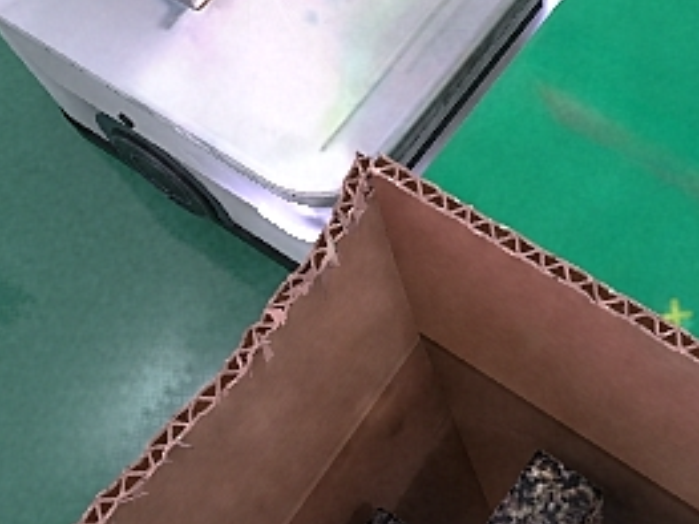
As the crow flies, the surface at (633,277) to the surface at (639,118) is 9 cm.
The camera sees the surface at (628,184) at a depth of 45 cm.
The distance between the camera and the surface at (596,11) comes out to 49 cm.
